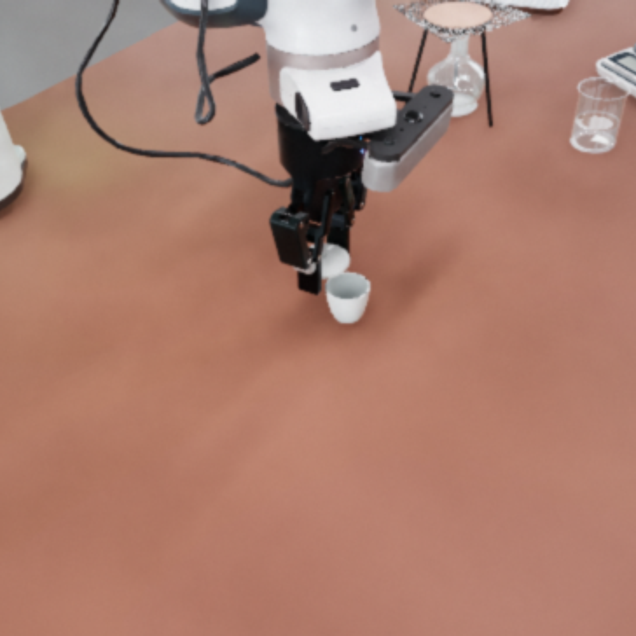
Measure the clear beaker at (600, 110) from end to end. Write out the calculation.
Physical size ≈ 9.1 cm
Opposite edges: (593, 153), (606, 77)
Size in pixels = √((606 - 593)² + (153 - 77)²) = 77 px
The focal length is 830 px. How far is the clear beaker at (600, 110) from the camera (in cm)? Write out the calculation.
Distance from the camera = focal length × physical size / size in pixels = 830 × 9.1 / 77 = 98.1 cm
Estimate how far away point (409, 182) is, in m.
0.989
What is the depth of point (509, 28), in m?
1.288
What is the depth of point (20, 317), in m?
0.865
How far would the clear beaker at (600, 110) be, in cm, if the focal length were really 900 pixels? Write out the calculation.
Distance from the camera = focal length × physical size / size in pixels = 900 × 9.1 / 77 = 106.4 cm
